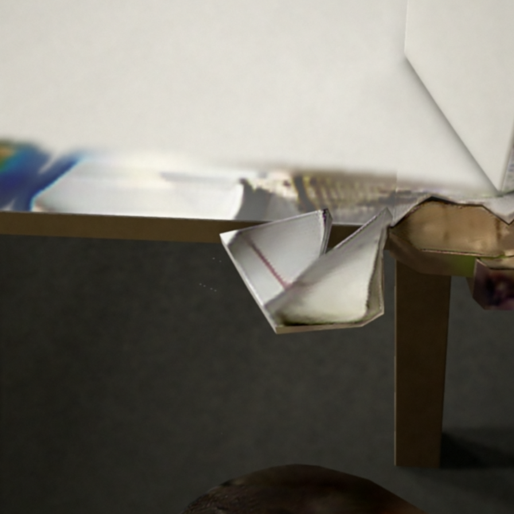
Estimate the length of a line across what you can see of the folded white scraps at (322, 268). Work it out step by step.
Physical size ~ 6.6 cm
Opposite edges: (241, 276), (383, 263)
Size in pixels = sqrt((383 - 241)**2 + (276 - 263)**2) = 143 px
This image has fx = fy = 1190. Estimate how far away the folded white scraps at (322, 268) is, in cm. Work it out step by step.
Depth = focal length * physical size / size in pixels = 1190 * 6.6 / 143 = 54.9 cm
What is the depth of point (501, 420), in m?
1.366
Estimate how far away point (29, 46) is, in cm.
65.9
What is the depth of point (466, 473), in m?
1.325
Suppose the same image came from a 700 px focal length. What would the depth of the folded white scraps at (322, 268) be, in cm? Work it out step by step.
Depth = focal length * physical size / size in pixels = 700 * 6.6 / 143 = 32.3 cm
